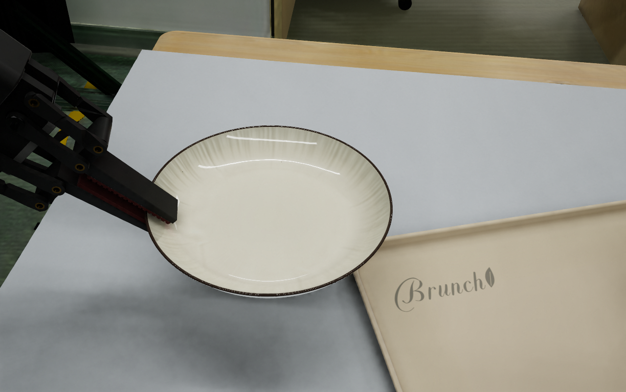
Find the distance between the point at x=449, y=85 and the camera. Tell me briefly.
The camera is 713 millimetres from the point at x=449, y=85.
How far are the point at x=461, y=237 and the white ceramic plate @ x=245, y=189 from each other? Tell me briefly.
They're about 204 millimetres apart.
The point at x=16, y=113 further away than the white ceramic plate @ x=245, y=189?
No.
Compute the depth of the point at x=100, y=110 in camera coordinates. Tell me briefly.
About 374 millimetres from the camera.
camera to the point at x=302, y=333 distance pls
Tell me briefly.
447 millimetres, roughly.
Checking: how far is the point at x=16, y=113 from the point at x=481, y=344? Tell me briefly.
I get 364 millimetres.
